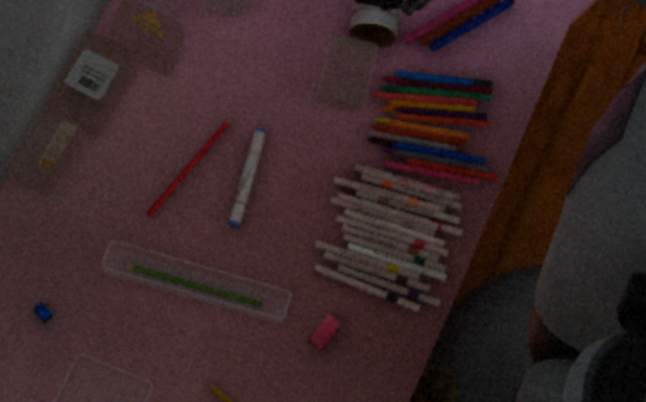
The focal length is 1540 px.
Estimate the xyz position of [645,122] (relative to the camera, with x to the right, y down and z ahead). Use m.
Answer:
(0.241, -0.059, 1.151)

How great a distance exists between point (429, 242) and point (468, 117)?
173 millimetres

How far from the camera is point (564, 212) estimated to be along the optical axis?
1.308 m

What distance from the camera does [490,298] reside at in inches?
82.85

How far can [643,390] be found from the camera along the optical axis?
1.082 meters

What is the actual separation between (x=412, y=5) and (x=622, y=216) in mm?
685

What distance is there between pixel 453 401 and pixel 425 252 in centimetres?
27.4

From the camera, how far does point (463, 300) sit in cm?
212.4

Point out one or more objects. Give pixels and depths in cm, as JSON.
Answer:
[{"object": "slim clear pencil case", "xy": [175, 267], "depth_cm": 183.5}]

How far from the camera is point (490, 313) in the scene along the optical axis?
2.090 metres

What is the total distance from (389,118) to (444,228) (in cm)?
15.9

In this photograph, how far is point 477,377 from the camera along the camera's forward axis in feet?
6.726

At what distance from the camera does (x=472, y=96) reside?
1931 millimetres

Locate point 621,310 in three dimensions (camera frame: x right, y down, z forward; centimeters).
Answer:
(22.6, 8.3, 116.3)

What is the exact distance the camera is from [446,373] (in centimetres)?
204.4
